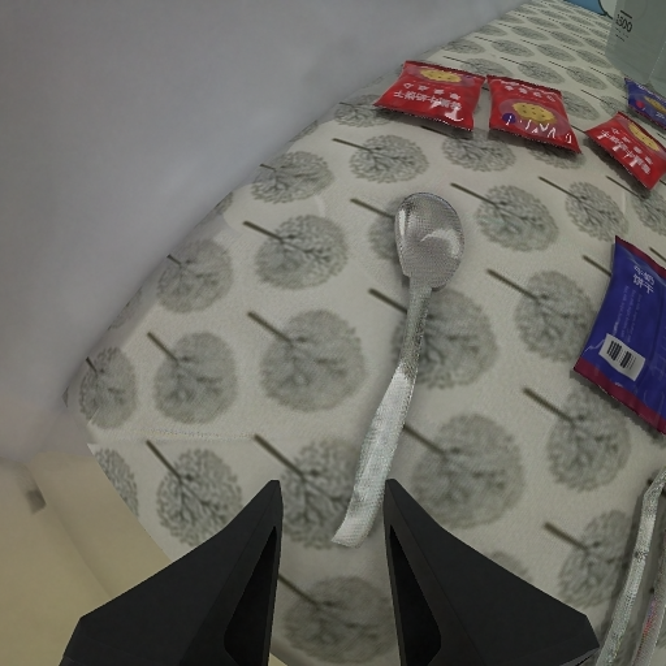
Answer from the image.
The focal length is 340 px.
The camera is separated from the red cookie packet near [531, 112] by 0.182 m.
The range from the camera to the metal spoon near [427, 243] is 0.169 m.
In the depth comparison of the blue cookie packet near [640, 104] and point [401, 514], the closer one is point [401, 514].
For point [38, 189] versus point [186, 234], the deeper object is point [186, 234].
Depth-wise, of point [314, 109] and point [129, 275], the nearer is point [129, 275].
